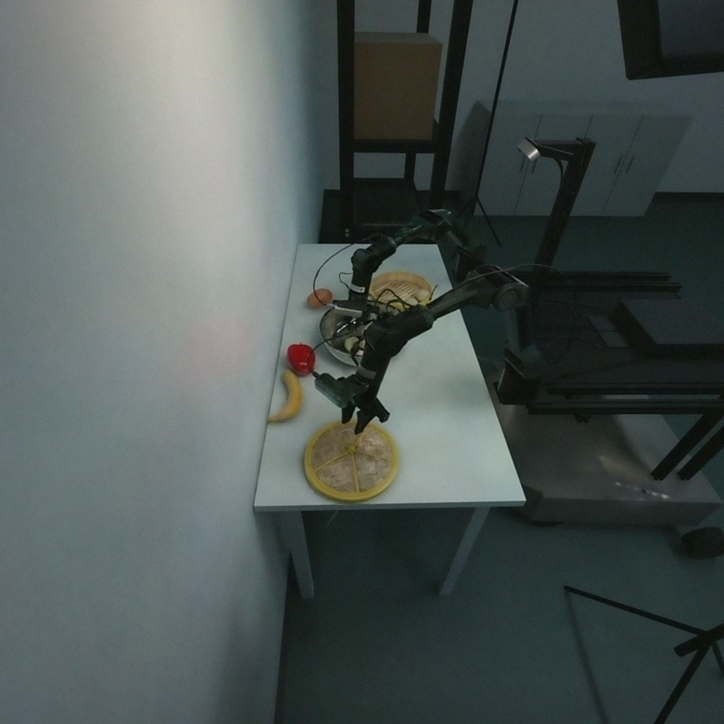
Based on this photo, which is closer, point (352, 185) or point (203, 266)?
point (203, 266)

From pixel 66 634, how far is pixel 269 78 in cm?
128.1

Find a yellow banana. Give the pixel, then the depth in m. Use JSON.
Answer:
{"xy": [294, 403], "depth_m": 1.067}

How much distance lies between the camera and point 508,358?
105.0 centimetres

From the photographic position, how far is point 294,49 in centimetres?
171.5

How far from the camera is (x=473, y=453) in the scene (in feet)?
3.289

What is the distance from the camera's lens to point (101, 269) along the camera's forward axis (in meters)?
0.350

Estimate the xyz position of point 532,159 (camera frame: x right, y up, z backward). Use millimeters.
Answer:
(400, 474, -970)

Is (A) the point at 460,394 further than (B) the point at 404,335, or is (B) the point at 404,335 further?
(A) the point at 460,394

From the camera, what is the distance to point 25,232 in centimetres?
26.8

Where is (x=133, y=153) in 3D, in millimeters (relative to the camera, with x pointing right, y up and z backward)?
(-223, 204, -404)

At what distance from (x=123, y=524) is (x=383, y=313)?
1.052m

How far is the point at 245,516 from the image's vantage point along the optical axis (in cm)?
83.8

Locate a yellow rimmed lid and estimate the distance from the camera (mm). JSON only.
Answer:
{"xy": [342, 461], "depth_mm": 941}

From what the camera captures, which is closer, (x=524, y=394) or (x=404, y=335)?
(x=404, y=335)

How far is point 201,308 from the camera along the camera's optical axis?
1.946ft

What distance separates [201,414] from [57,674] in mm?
331

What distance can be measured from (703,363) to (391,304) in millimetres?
978

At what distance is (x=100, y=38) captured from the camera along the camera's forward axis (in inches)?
13.81
